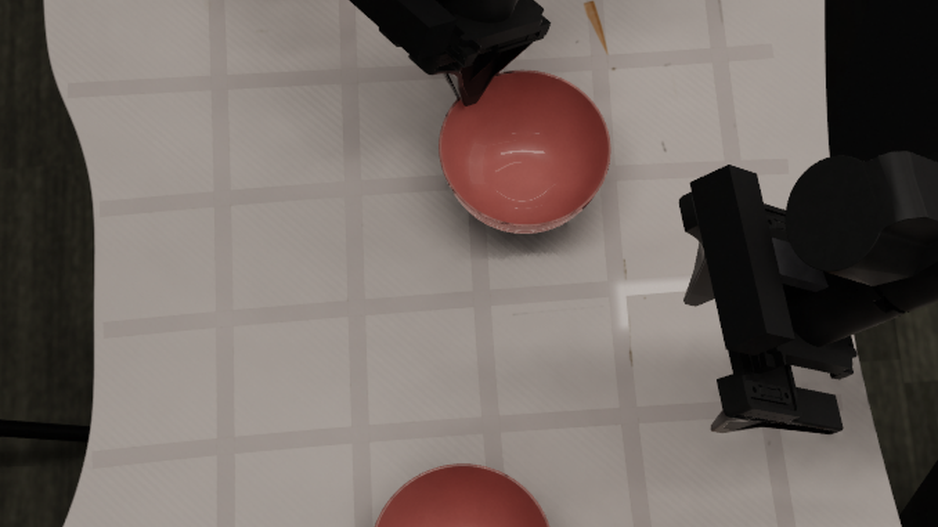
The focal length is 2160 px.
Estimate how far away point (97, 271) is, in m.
1.494
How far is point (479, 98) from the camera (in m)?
1.478
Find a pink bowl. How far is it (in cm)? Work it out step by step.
Position in the image: (536, 123)
Opposite edges: (454, 194), (597, 108)
Apparent size = sqrt((597 - 454)**2 + (194 - 108)**2) = 167 px
Actual size ~ 11.4 cm
Distance = focal length * actual size / apparent size = 2160 * 11.4 / 167 = 147.4 cm
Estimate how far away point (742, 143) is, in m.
1.539
